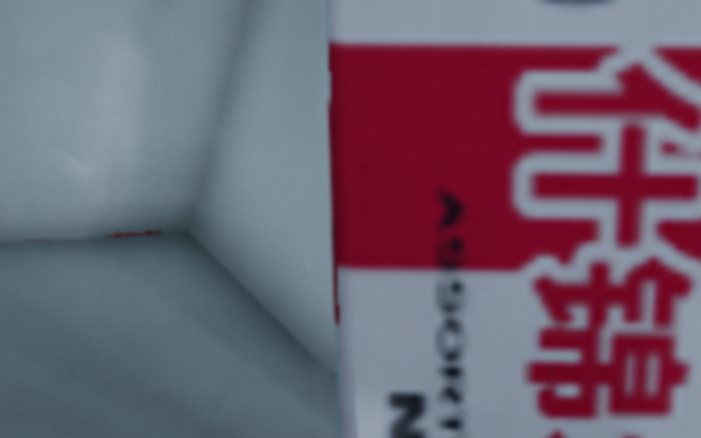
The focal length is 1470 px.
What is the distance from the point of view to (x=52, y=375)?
0.279 m

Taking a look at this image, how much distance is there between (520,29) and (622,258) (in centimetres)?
1.3

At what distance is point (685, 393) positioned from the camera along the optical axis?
78mm

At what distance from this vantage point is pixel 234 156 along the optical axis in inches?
13.05

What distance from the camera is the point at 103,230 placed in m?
0.332

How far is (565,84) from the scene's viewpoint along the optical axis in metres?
0.072

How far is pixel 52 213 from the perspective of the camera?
1.056 ft

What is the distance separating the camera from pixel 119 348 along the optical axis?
294 mm

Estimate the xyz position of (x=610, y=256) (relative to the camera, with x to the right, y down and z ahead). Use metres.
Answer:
(0.013, 0.002, 0.075)

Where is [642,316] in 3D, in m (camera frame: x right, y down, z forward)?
(0.015, 0.005, 0.077)

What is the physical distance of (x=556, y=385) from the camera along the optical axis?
0.079 m

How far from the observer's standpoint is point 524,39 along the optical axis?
7.1 cm

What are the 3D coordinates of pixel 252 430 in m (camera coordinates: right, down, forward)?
(-0.019, 0.040, 0.281)
